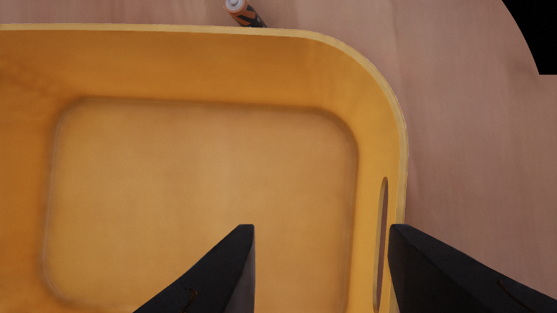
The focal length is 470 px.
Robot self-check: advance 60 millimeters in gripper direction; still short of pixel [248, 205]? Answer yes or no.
Yes

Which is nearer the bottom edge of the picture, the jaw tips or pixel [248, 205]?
The jaw tips

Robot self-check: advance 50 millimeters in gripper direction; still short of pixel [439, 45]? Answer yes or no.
Yes

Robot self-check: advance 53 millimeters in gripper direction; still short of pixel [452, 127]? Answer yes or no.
Yes

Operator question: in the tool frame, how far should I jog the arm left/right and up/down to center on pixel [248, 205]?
Left: 28 millimeters and down: 40 millimeters

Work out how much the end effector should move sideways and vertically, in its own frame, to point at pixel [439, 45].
Right: 64 millimeters and up: 38 millimeters

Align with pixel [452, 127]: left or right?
Right

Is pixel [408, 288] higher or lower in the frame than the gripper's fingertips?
Lower

